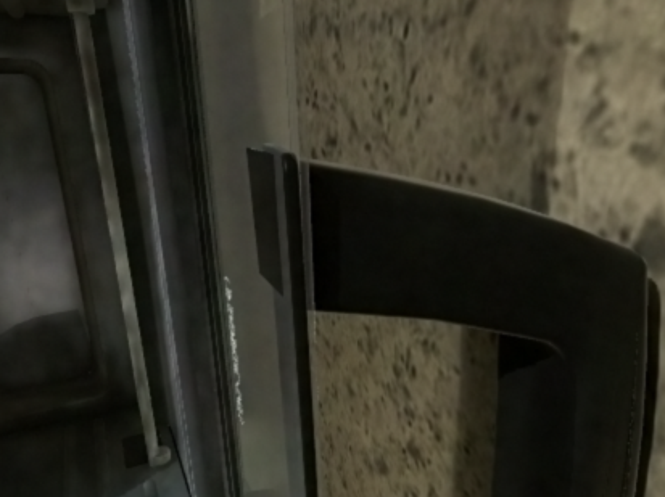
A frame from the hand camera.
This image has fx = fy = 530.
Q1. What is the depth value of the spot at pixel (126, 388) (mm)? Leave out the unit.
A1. 417

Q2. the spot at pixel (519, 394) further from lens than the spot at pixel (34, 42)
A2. nope

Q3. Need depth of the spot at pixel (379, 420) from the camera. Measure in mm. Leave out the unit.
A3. 169

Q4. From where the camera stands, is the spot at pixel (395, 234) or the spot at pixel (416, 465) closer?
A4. spot at pixel (395, 234)

